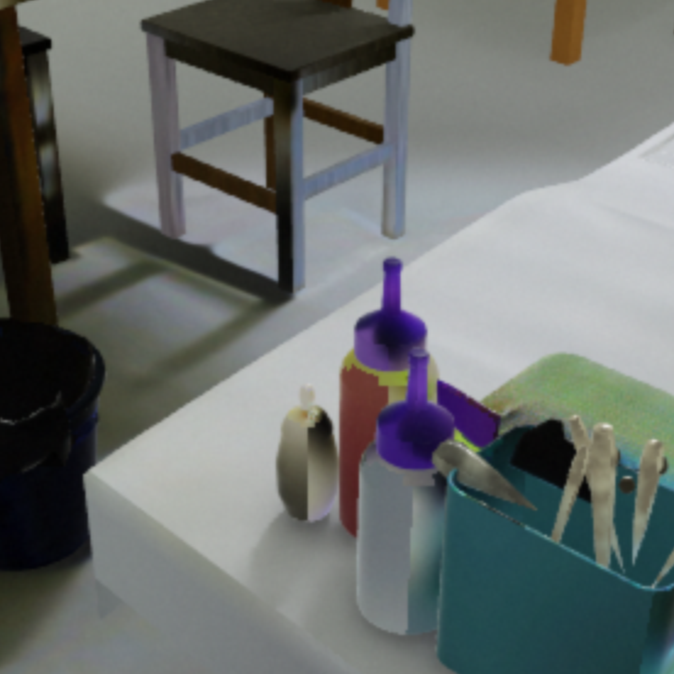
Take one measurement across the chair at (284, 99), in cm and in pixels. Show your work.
Real size ≈ 48.0 cm
Edges: (151, 92), (407, 106)
Apparent size = √((407 - 151)² + (106 - 92)²) = 256 px
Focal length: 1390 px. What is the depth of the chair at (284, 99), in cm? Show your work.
Distance = focal length × real size / apparent size = 1390 × 48.0 / 256 = 260.6 cm
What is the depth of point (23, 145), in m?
1.97
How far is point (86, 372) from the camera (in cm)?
192.8
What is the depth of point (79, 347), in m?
1.95
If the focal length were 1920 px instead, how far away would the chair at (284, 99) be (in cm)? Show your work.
Distance = focal length × real size / apparent size = 1920 × 48.0 / 256 = 360.0 cm
